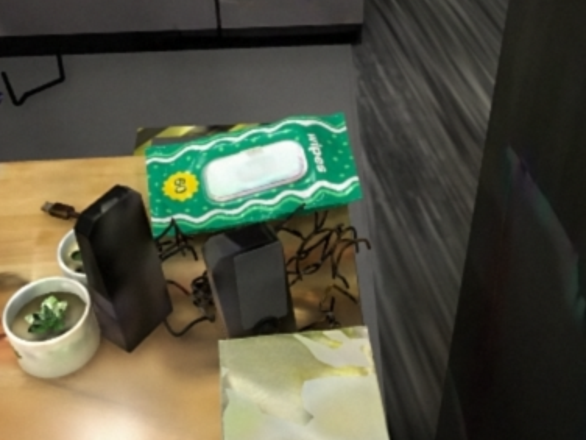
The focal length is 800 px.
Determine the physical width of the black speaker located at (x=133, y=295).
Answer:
2.8 in.
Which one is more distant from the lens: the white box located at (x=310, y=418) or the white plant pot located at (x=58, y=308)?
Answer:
The white plant pot.
